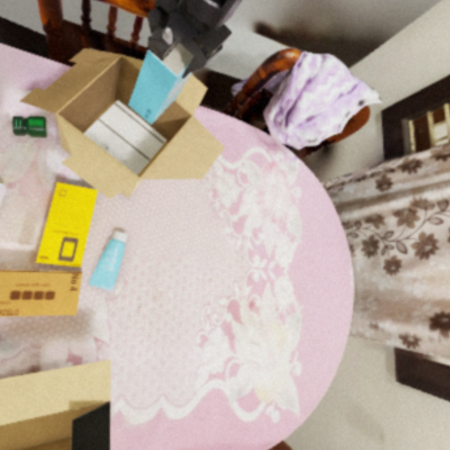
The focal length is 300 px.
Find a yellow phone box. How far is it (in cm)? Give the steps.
Pixel: (64, 225)
Edges: (58, 264), (76, 185)
Span in pixels = √((76 − 58)² + (264 − 185)²) = 81 px
Real span ≈ 16.9 cm
Depth = focal length × real span ÷ span in pixels = 300 × 16.9 ÷ 81 = 62.6 cm
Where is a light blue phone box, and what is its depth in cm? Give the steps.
Pixel: (160, 96)
Edges: (136, 81), (175, 98)
Span in pixels = √((175 − 136)² + (98 − 81)²) = 43 px
Real span ≈ 8.3 cm
Depth = focal length × real span ÷ span in pixels = 300 × 8.3 ÷ 43 = 57.9 cm
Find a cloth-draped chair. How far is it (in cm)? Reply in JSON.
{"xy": [293, 114], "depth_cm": 84.0}
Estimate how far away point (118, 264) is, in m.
0.70
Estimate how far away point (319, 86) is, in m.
0.80
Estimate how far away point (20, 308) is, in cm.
55.2
